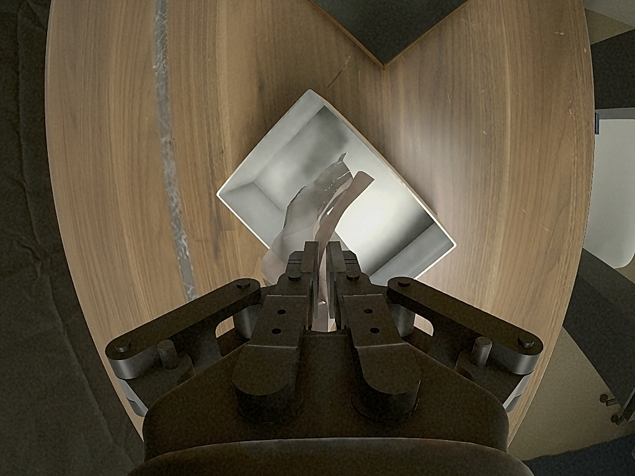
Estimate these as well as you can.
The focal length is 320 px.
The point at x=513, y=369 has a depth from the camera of 72 mm.
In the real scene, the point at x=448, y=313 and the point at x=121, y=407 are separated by 705 mm, point to point.
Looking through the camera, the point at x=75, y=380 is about 410 mm away.
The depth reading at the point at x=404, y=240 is 306 mm.
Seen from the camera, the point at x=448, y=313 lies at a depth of 91 mm.
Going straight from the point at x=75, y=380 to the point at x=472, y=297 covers 631 mm.
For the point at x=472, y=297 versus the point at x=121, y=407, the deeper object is the point at x=121, y=407.
